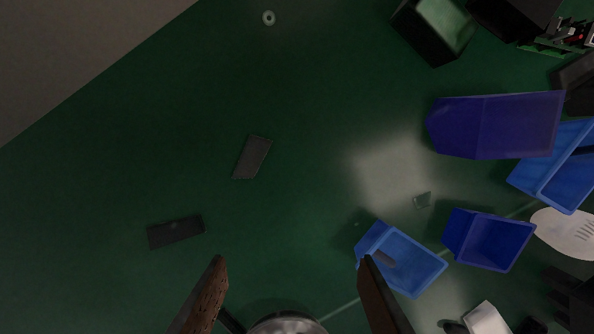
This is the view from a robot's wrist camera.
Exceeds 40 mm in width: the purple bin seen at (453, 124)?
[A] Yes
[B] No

A

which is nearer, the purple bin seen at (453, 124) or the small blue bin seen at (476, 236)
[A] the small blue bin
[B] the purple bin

B

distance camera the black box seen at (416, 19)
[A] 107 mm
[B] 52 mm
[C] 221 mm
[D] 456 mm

C

